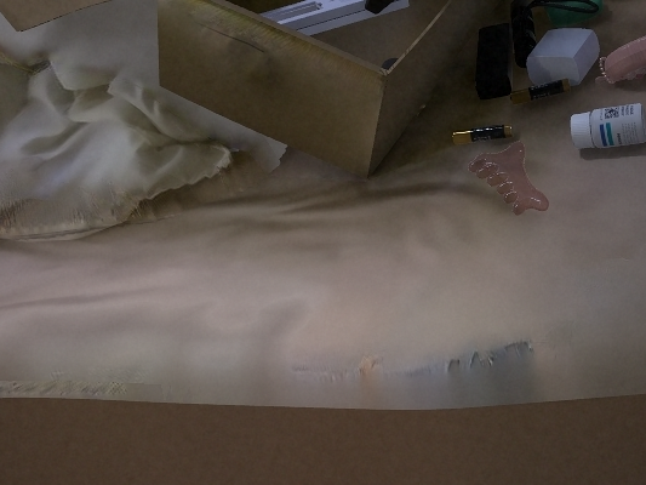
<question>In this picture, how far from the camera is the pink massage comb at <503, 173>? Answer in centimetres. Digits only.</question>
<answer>84.5</answer>
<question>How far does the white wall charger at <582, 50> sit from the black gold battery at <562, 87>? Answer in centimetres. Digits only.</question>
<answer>3.3</answer>
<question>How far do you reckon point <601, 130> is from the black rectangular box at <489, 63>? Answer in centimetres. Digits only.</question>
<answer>14.9</answer>
